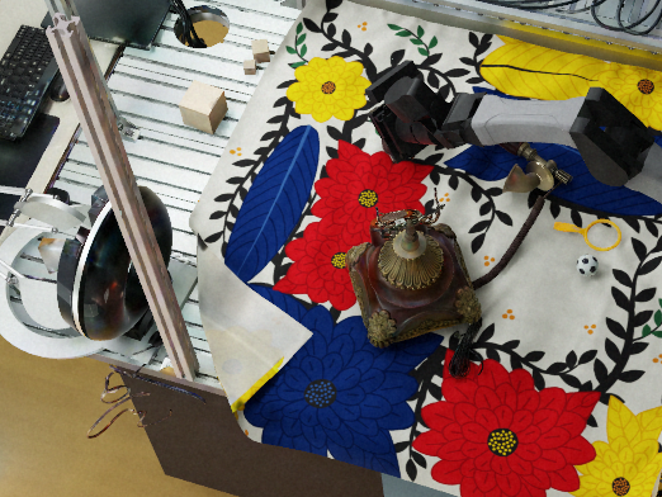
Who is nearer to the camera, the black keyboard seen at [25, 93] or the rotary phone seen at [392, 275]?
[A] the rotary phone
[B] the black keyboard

A

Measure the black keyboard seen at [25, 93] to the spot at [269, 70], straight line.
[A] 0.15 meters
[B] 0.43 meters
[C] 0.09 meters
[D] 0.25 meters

B

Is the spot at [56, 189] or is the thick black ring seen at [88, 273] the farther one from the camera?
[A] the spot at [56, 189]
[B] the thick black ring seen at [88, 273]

A

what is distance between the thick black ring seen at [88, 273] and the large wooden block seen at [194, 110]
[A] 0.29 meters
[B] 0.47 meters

B

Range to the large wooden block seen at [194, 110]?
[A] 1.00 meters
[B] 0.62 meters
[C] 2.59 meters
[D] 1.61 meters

C

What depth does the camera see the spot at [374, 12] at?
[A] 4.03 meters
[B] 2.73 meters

B

